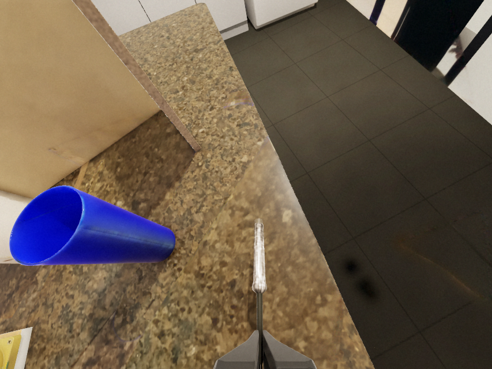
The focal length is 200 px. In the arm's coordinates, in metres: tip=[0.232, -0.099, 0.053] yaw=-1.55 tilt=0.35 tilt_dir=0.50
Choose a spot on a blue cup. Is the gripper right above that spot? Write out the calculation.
Blue cup: pixel (40, 235)
Going straight down, the gripper lands at: (270, 315)
Gap right in the image ≈ -0.192 m
Gap up in the image ≈ 0.079 m
Image right, in the arm's axes = (cos(yaw), sin(yaw)) = (cos(-1.55), sin(-1.55)) = (0.021, -1.000)
Image up, in the arm's axes = (-sin(yaw), cos(yaw)) = (1.000, 0.021)
Move = gap right × image right + gap up × image up = -0.192 × (0.021, -1.000) + 0.079 × (1.000, 0.021) = (0.075, 0.194) m
Goal = tip + move = (0.232, -0.099) + (0.075, 0.194) = (0.307, 0.095) m
Distance to move = √(0.075² + 0.194²) = 0.208 m
Lined up (within 0.02 m)? 0.208 ≥ 0.02, so no
